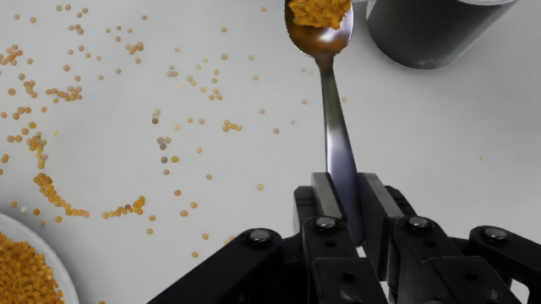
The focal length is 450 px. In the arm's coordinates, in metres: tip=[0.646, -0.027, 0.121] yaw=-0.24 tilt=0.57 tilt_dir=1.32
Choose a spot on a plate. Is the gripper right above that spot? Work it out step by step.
Plate: pixel (11, 227)
Spot straight below the gripper: (297, 224)
Gap right in the image ≈ -0.190 m
Gap up in the image ≈ -0.001 m
Image right, in the arm's axes = (cos(yaw), sin(yaw)) = (cos(-0.24), sin(-0.24)) = (0.971, -0.238)
Image up, in the arm's axes = (-sin(yaw), cos(yaw)) = (0.238, 0.971)
Move = gap right × image right + gap up × image up = -0.190 × (0.971, -0.238) + (-0.001) × (0.238, 0.971) = (-0.185, 0.044) m
New position = tip + move = (0.646, -0.027) + (-0.185, 0.044) = (0.461, 0.017) m
Distance to move = √((-0.185)² + 0.044²) = 0.190 m
Lined up (within 0.02 m)? 0.190 ≥ 0.02, so no
